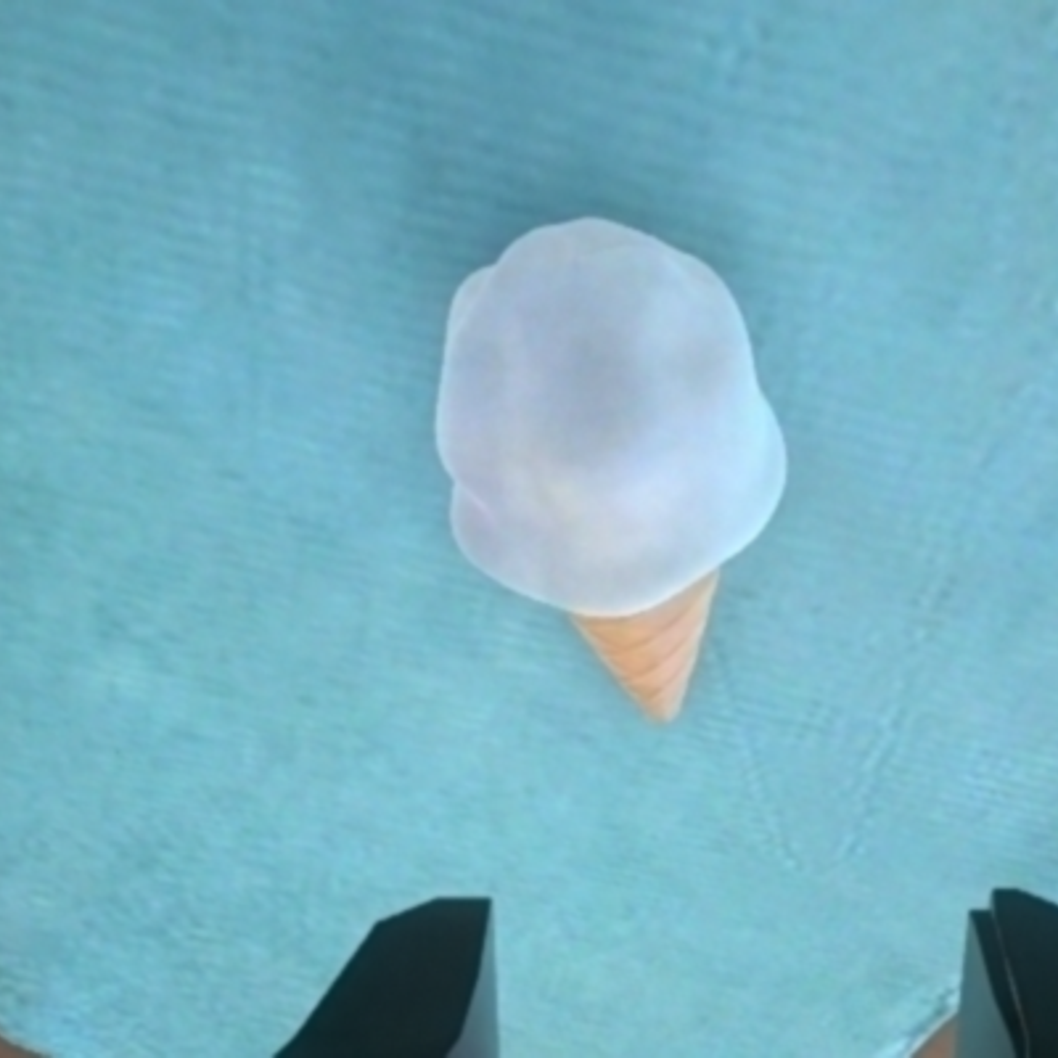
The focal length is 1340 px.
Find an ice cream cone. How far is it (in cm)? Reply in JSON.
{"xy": [617, 347], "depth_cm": 14.0}
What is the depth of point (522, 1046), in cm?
27.2
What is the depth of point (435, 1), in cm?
15.9
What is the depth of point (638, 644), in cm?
18.2
